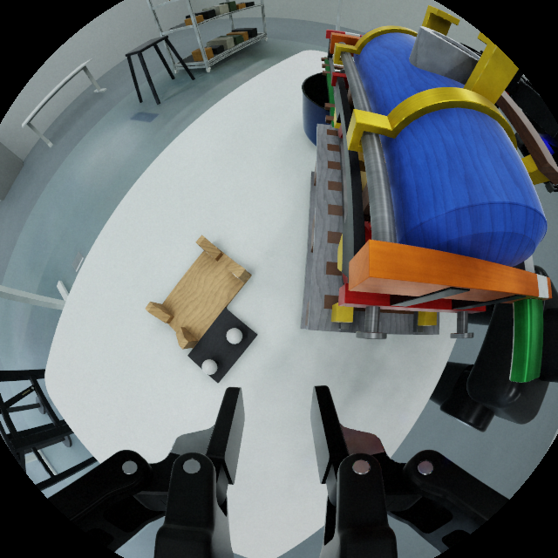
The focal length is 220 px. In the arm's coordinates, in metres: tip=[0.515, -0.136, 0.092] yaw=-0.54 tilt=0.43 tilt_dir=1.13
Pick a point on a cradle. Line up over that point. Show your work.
Cradle: pixel (193, 306)
Where the gripper would land: (284, 355)
Offset right in the picture ≈ -0.113 m
Offset up in the picture ≈ 0.057 m
Picture right, in the arm's axes = (cos(yaw), sin(yaw)) = (cos(-0.54), sin(-0.54)) = (0.858, -0.514)
Picture up, in the arm's axes = (-sin(yaw), cos(yaw)) = (0.514, 0.858)
Move = offset right × picture right + offset up × picture up = -0.113 × (0.858, -0.514) + 0.057 × (0.514, 0.858) = (-0.068, 0.107) m
Target = tip + move = (0.515, -0.136) + (-0.068, 0.107) = (0.447, -0.029) m
Length of the move = √((-0.068)² + 0.107²) = 0.127 m
Lined up before moving (within 0.02 m)? 0.127 ≥ 0.02, so no
